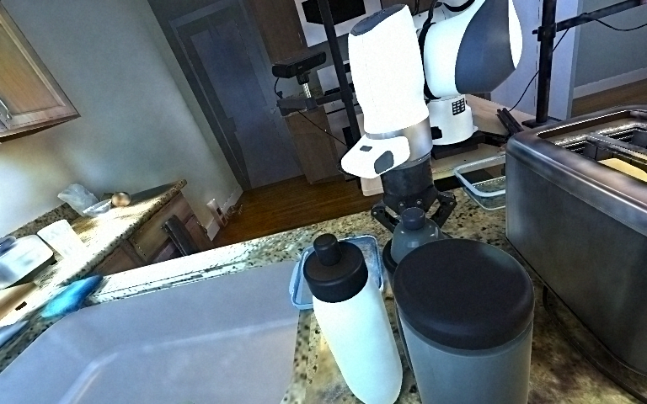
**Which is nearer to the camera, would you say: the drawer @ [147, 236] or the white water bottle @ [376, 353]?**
the white water bottle

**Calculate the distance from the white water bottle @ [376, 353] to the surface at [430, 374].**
approx. 107 millimetres

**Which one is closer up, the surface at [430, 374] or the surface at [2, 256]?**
the surface at [430, 374]

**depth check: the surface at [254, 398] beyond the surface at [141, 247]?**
no

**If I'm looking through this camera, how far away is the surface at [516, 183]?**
approx. 386 millimetres

